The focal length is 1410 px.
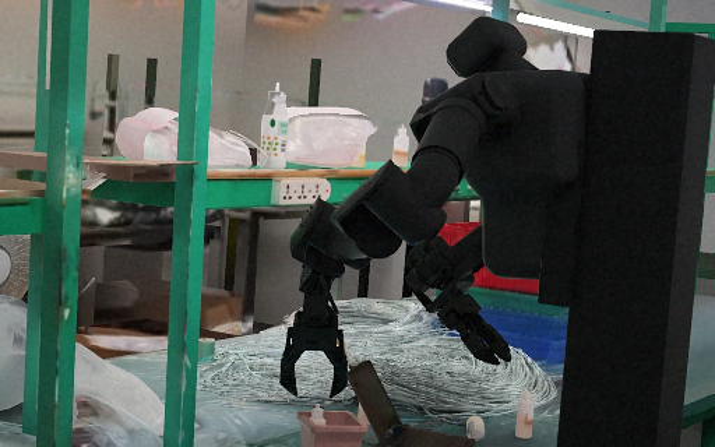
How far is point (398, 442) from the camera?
2728 millimetres

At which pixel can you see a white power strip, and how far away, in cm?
(295, 186), 277.7 cm

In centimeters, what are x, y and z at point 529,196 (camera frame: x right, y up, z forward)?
(30.0, 4.7, 245.3)

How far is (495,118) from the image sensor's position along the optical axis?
2338 millimetres

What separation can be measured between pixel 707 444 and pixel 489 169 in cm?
177.4

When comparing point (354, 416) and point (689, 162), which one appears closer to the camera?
point (689, 162)

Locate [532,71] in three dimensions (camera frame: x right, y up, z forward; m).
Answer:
(0.304, 0.263, 2.443)

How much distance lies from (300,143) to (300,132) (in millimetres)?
31

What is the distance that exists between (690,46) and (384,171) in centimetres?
59.5

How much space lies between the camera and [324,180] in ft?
9.394

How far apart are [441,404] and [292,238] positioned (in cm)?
91.7

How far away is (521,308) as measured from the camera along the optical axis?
3907 mm

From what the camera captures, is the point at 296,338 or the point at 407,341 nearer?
the point at 296,338

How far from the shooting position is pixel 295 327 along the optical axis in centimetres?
243.8

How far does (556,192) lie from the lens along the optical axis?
2.421 meters

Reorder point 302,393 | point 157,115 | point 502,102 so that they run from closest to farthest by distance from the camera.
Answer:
point 502,102
point 157,115
point 302,393

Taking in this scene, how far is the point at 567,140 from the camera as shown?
2.400 metres

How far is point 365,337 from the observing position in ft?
12.936
